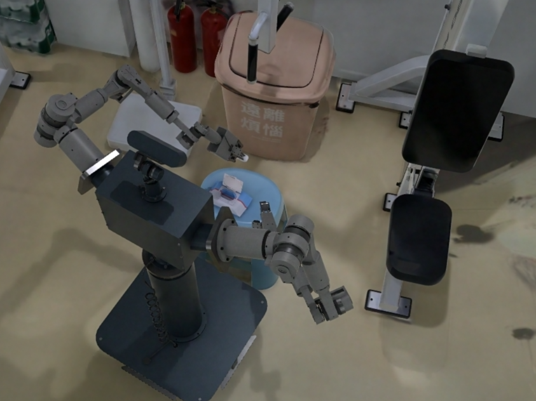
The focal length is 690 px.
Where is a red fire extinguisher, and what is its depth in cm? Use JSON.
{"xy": [182, 57], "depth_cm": 348.1}
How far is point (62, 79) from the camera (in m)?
3.550
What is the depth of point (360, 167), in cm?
336.5
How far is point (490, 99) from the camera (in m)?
2.269
